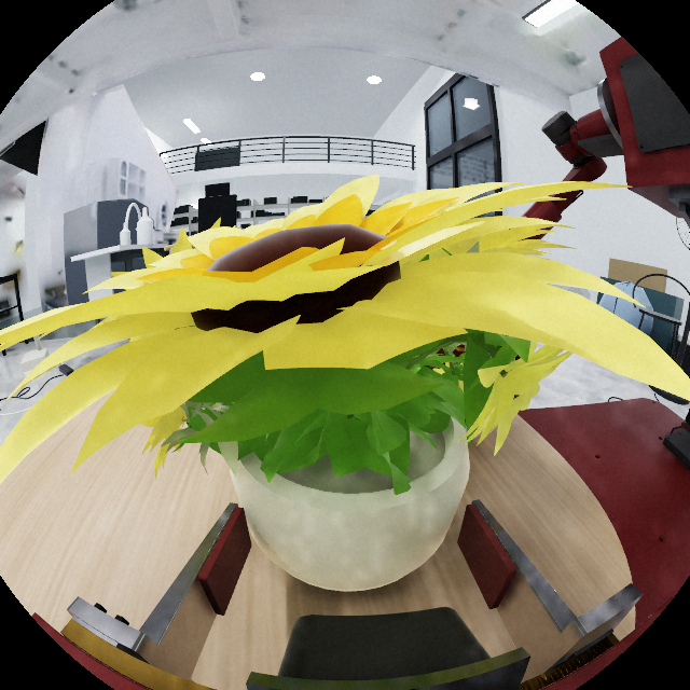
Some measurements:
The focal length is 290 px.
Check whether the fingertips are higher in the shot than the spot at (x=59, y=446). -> No.
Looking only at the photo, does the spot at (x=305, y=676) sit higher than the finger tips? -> No.
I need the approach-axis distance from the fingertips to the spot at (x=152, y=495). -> About 41 mm, forward only.
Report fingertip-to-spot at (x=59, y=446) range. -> That's about 277 mm.
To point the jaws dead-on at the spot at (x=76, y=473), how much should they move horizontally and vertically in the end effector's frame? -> The sideways and vertical offset from the gripper's axis to the spot at (x=76, y=473) is 218 mm to the left and 28 mm down.
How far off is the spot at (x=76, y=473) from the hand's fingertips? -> 223 mm away.
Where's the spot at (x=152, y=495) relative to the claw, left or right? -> It's left for the spot at (x=152, y=495).
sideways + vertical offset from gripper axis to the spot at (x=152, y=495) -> Go 134 mm to the left and 27 mm down.
